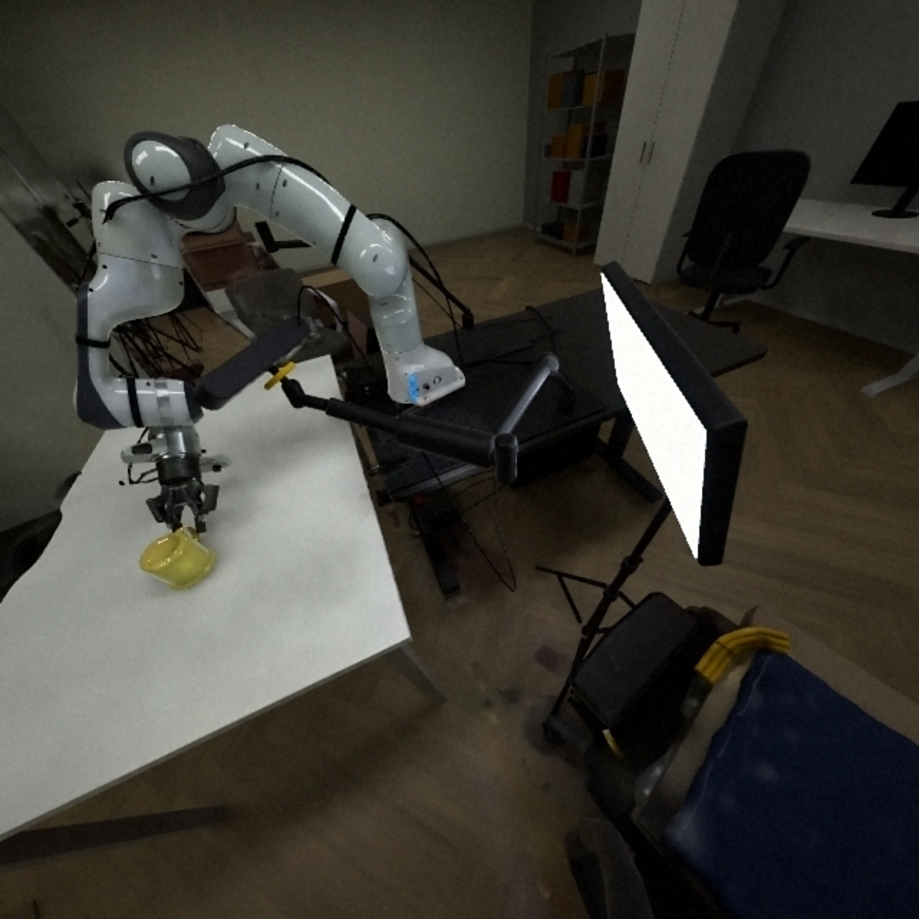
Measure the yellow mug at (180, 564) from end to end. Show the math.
Real size ≈ 11.9 cm
Opposite edges: (159, 537), (196, 583)
Size in the image = √((196 − 159)² + (583 − 537)²) = 59 px
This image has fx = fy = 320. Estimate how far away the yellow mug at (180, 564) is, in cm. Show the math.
Distance from the camera = focal length × real size / size in the image = 320 × 11.9 / 59 = 64.5 cm
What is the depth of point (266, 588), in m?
0.653
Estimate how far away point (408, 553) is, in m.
1.485
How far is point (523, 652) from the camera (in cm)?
116.8
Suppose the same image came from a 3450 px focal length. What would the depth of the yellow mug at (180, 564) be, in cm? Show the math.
Distance from the camera = focal length × real size / size in the image = 3450 × 11.9 / 59 = 695.8 cm
